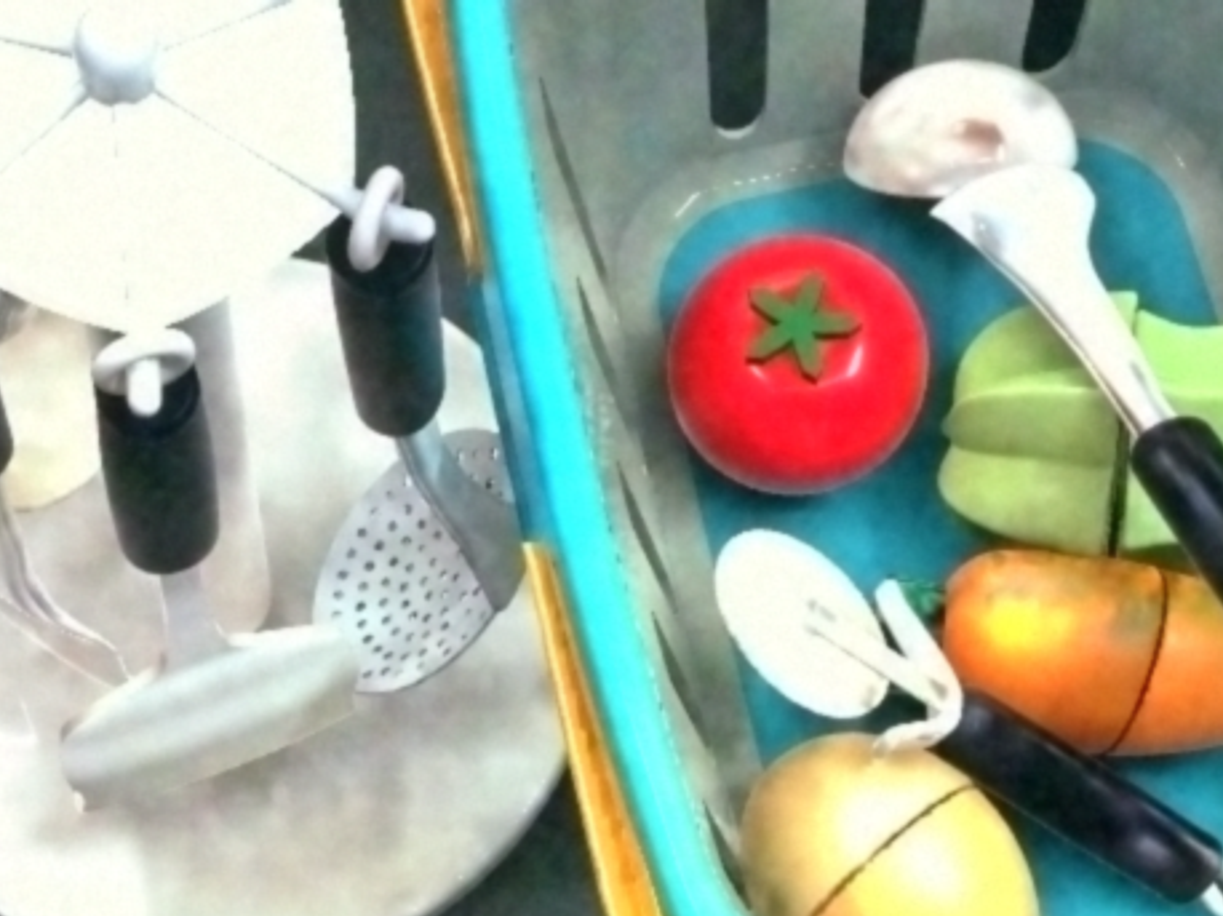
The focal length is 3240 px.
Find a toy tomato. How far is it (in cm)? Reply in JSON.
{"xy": [791, 383], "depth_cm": 56.4}
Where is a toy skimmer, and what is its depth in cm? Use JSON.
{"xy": [401, 321], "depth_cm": 42.4}
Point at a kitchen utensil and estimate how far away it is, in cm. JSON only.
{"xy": [943, 142], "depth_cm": 57.3}
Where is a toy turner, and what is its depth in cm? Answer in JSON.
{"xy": [263, 703], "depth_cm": 51.5}
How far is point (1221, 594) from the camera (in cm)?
51.4
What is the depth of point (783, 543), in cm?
54.8
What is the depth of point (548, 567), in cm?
47.3
